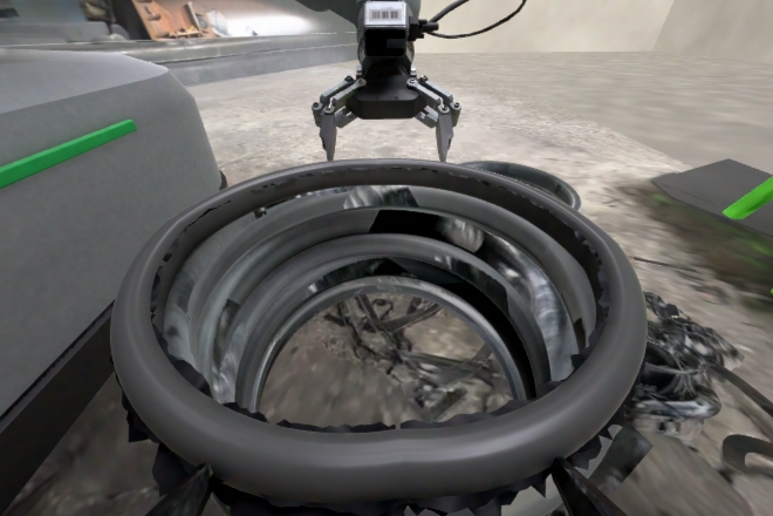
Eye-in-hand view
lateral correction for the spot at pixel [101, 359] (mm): 221 left
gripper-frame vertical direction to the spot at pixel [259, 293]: down
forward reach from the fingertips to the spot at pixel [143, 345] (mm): 13
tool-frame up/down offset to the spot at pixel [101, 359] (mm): 52 down
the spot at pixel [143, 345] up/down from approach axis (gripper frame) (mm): 24 up
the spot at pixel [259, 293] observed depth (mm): 262
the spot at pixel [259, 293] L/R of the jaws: left
